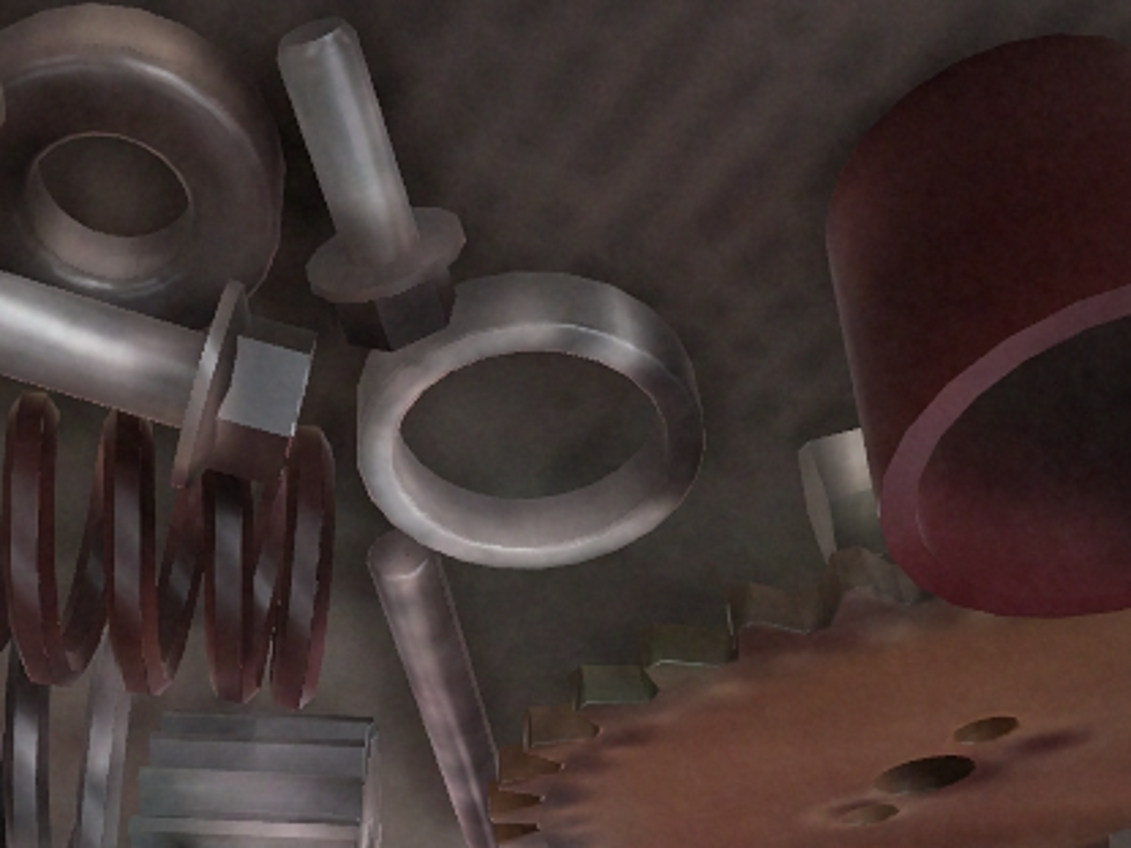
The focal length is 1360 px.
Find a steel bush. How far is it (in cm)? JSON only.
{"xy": [516, 317], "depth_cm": 8.1}
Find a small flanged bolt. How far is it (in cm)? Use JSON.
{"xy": [366, 260], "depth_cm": 7.5}
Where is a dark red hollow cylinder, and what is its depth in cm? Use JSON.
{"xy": [1126, 464], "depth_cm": 7.5}
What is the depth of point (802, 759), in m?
0.106
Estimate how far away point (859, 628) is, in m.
0.087
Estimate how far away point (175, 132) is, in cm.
7.0
